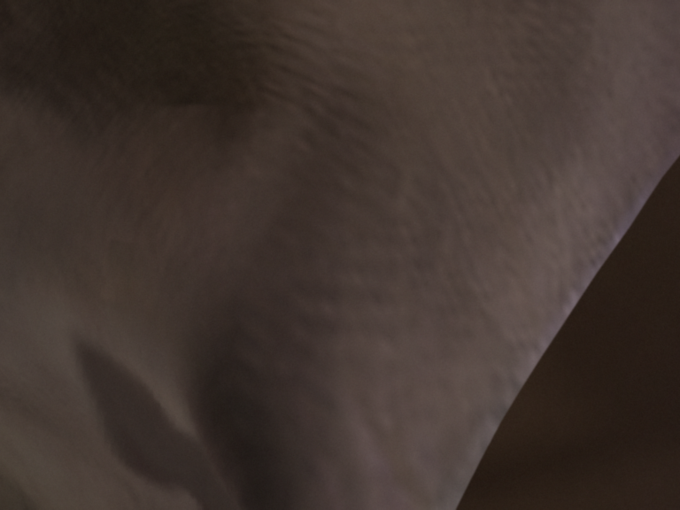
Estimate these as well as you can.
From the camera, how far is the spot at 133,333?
7 inches

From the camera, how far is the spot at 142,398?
7 inches

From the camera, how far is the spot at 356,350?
5 inches

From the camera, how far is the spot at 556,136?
7 inches

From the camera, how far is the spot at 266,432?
5 inches

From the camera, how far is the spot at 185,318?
6 inches

